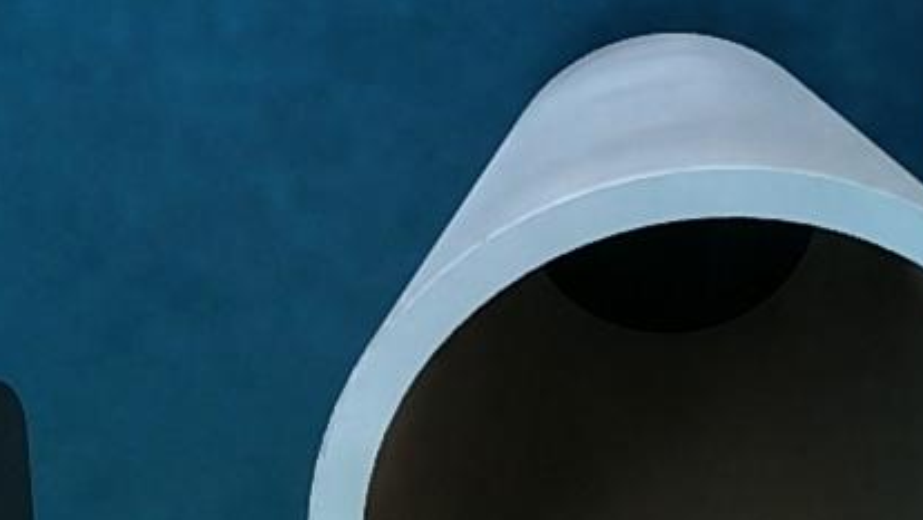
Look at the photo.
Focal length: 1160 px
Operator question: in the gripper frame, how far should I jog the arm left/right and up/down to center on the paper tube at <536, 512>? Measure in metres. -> left 0.010 metres, down 0.014 metres
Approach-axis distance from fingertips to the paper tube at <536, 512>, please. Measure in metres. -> 0.027 metres
